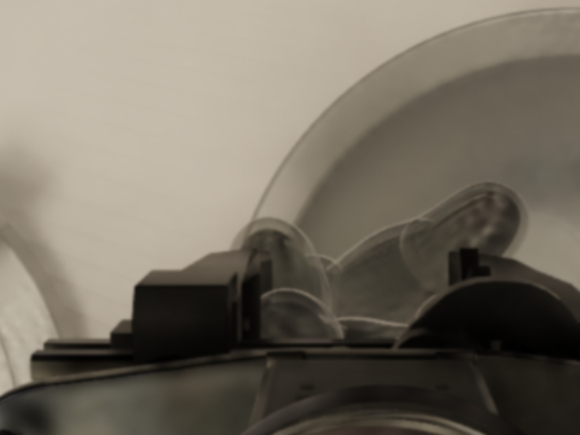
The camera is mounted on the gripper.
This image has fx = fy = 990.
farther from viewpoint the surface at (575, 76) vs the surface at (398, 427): surface at (575, 76)
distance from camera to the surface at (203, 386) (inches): 5.1
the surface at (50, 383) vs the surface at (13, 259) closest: surface at (50, 383)
